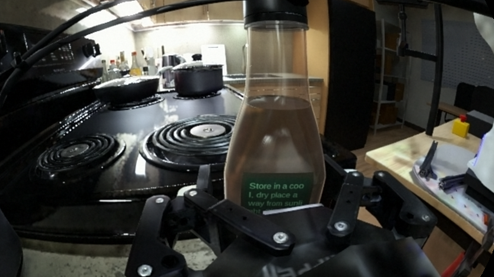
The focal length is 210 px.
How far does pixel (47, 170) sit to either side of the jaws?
281 millimeters to the left

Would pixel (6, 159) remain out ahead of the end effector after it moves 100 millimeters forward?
No

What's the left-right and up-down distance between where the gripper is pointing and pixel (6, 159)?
422 millimeters to the left, 37 millimeters down

